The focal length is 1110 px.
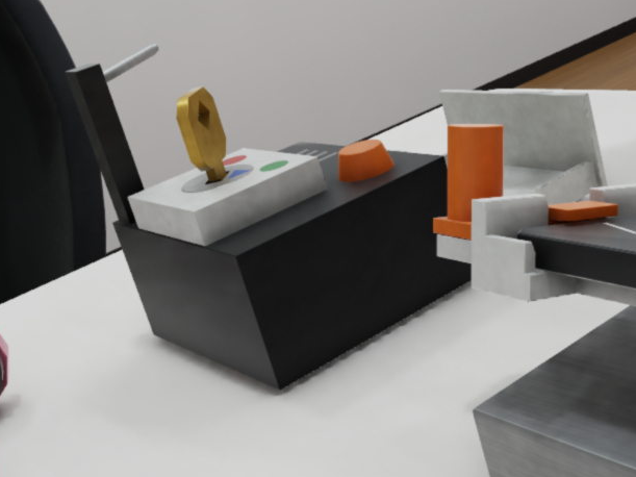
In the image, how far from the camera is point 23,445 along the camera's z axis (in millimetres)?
442

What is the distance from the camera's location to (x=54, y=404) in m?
0.471

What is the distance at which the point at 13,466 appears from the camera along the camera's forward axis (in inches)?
16.83

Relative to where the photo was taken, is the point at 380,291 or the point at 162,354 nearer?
the point at 380,291

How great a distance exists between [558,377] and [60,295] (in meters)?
0.362

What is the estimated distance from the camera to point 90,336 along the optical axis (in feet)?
1.754

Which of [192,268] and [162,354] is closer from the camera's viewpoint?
[192,268]

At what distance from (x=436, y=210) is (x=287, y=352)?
3.34 inches

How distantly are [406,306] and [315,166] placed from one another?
0.218ft

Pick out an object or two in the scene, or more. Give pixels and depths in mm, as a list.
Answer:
- black box [265,234]: 412 mm
- key [208,137]: 445 mm

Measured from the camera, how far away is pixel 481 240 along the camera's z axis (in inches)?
11.44

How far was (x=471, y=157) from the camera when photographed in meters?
0.333

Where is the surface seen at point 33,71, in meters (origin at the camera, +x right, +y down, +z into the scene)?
(-0.278, -0.165, 1.129)

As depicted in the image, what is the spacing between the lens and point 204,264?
0.425 m

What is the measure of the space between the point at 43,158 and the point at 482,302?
80.6 centimetres

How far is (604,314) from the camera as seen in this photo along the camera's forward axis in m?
0.399

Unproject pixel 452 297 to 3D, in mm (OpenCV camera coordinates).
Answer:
(55, 24, 454)
